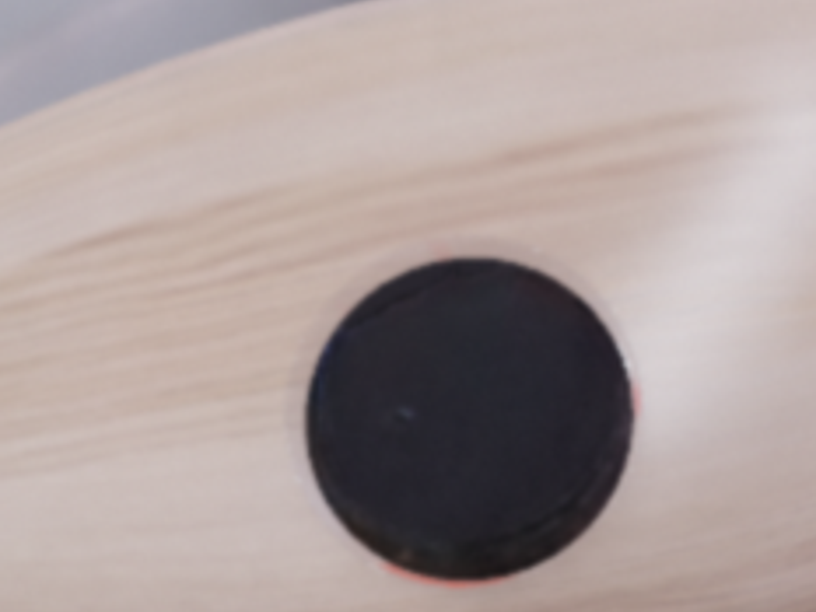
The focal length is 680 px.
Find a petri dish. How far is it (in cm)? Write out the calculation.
Location: (397, 386)
Edge pixels: (336, 540), (593, 283)
Apparent size = √((593 - 336)² + (540 - 283)²) = 363 px
Real size ≈ 9.1 cm
Distance = focal length × real size / apparent size = 680 × 9.1 / 363 = 17.0 cm
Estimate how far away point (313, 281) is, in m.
0.190
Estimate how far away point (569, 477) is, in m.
0.158
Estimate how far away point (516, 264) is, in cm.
18.0
